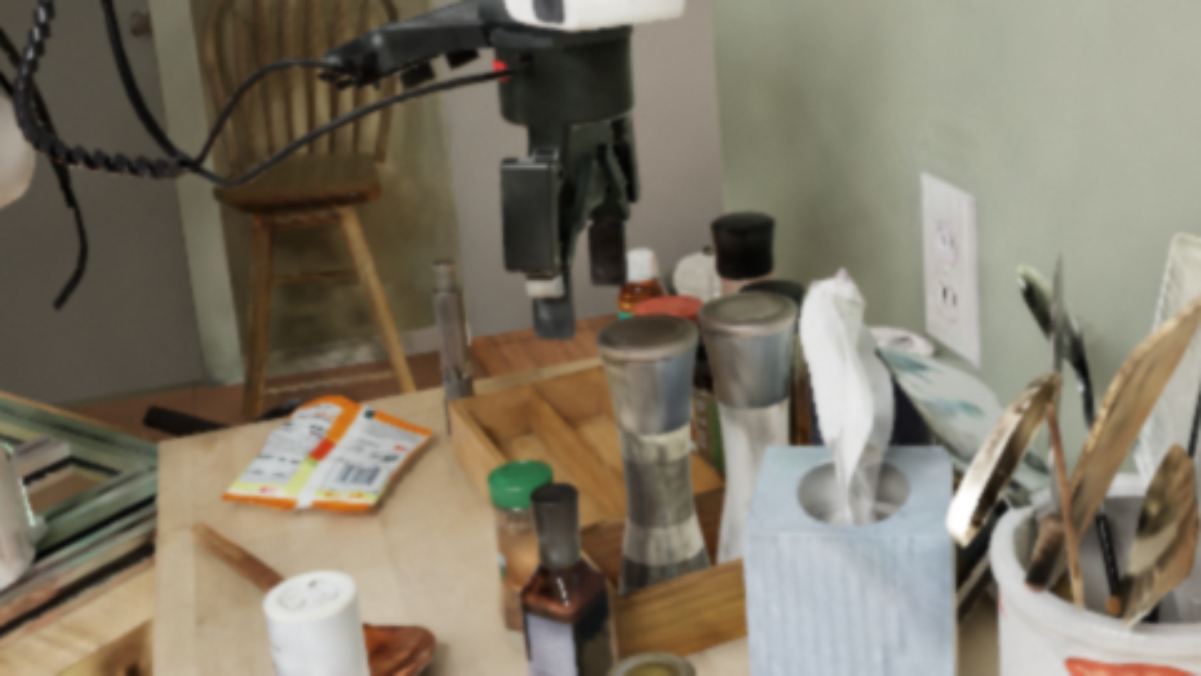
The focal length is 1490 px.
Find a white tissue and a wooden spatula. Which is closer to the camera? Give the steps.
White tissue: at (836, 339), depth ~ 86.7 cm
Wooden spatula: at (1112, 439), depth ~ 62.5 cm
Compare the depths: 62.5 < 86.7
Answer: wooden spatula
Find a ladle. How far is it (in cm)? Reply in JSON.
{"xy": [1007, 454], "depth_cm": 56.7}
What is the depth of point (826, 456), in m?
0.892
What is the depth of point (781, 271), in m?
1.322
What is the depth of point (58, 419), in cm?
151.5
